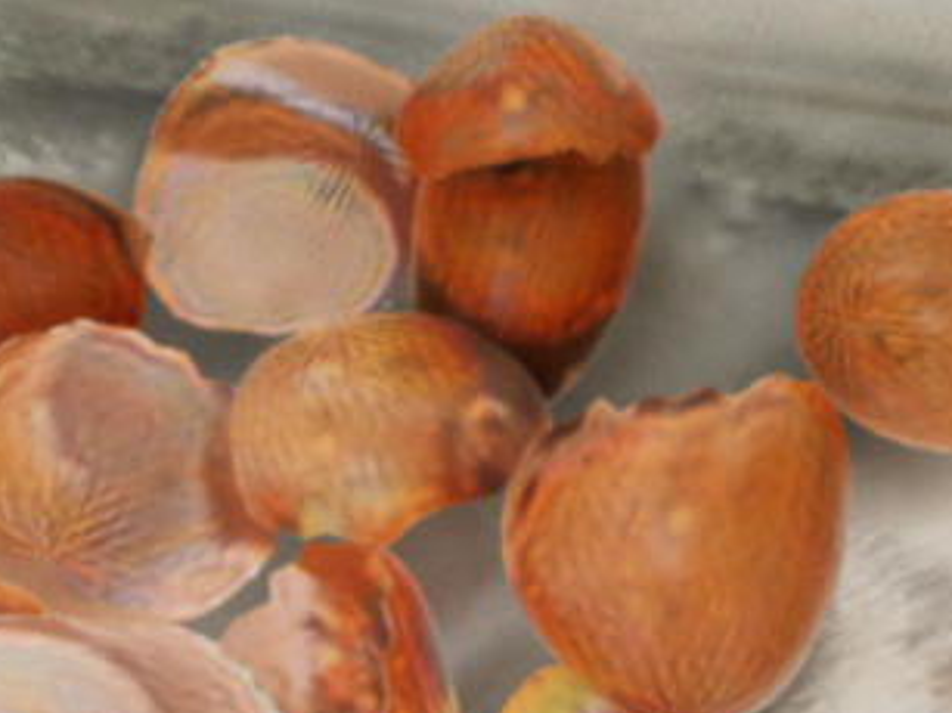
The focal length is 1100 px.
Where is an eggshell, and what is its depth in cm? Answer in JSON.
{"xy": [686, 578], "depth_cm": 11.8}
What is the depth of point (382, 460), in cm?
13.3
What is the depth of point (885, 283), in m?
0.15
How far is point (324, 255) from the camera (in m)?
0.18
